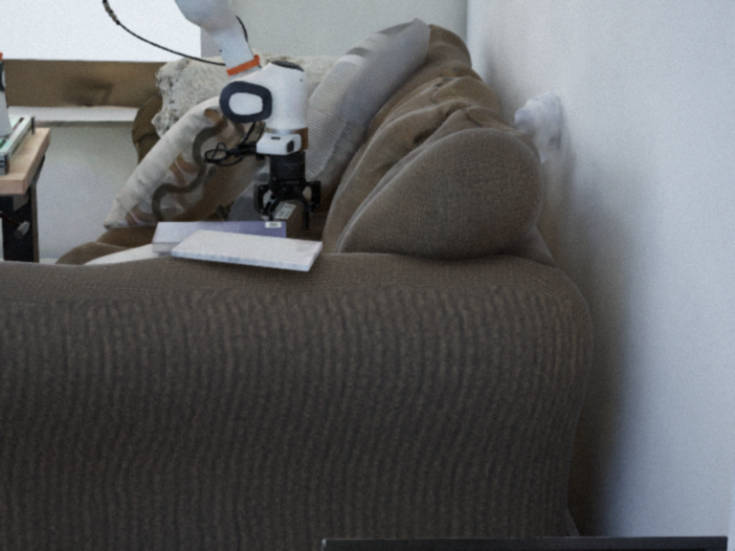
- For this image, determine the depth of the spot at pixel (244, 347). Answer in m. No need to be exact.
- About 1.8 m.
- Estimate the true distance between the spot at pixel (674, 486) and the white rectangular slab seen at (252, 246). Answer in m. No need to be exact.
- About 0.6 m.
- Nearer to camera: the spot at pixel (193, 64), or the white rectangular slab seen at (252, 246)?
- The white rectangular slab seen at (252, 246).
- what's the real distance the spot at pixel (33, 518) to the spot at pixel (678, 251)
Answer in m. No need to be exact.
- About 1.0 m.
